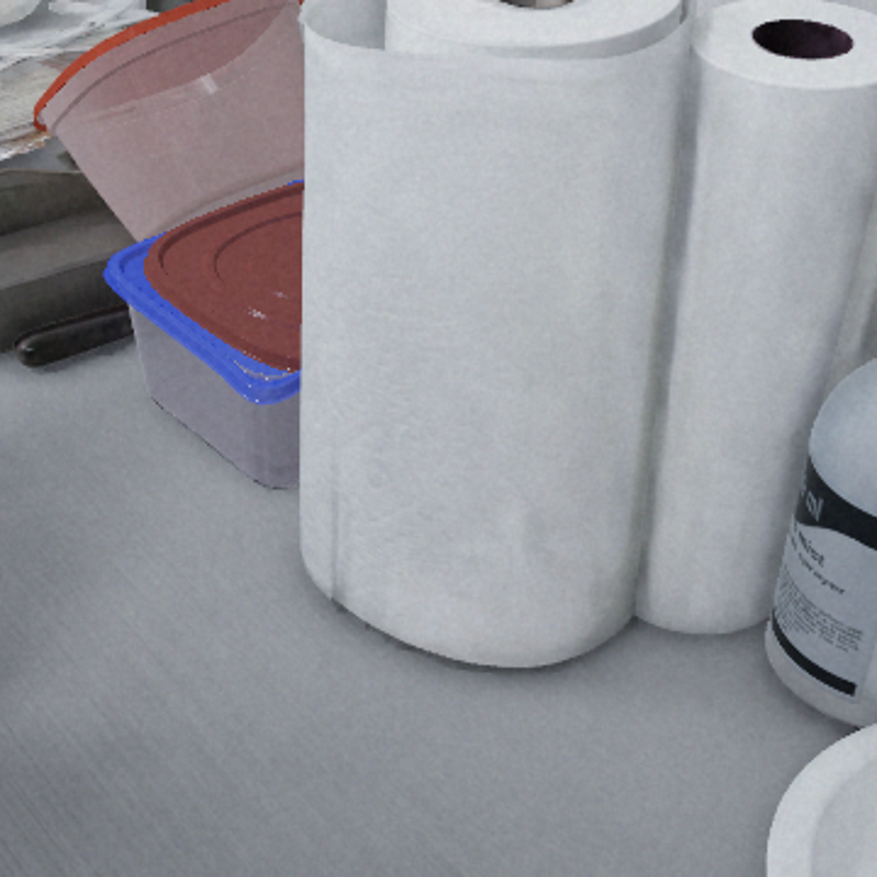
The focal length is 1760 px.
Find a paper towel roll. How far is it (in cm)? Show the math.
Position in the image: (488, 213)
Edges: (302, 329), (662, 334)
Apparent size = sqrt((662 - 302)^2 + (334 - 329)^2) = 360 px
Physical size: about 15.4 cm
Depth = focal length * physical size / apparent size = 1760 * 15.4 / 360 = 75.3 cm
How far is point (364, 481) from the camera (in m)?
0.786
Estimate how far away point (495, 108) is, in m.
0.667
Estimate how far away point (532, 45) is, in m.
0.698
